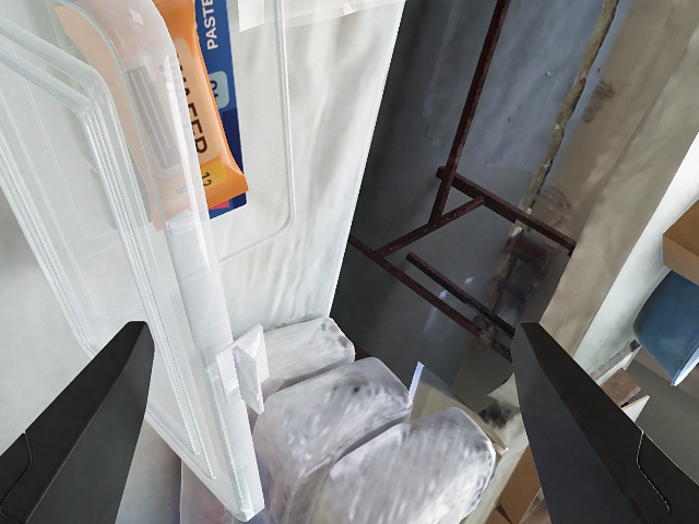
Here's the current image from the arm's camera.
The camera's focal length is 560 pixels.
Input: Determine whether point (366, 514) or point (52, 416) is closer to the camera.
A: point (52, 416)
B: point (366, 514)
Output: A
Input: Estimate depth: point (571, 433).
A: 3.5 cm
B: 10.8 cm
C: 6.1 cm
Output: B
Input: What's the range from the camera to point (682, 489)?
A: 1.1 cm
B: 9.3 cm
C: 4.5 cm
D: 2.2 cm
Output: B
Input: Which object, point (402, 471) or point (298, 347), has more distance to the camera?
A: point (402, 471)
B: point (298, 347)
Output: B
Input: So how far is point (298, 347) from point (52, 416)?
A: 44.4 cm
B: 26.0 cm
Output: B
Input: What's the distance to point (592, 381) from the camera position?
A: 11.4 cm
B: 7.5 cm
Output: A
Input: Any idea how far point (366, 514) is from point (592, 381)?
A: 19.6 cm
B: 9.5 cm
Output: A
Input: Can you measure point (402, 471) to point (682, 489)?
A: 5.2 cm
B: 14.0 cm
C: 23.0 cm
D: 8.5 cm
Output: C
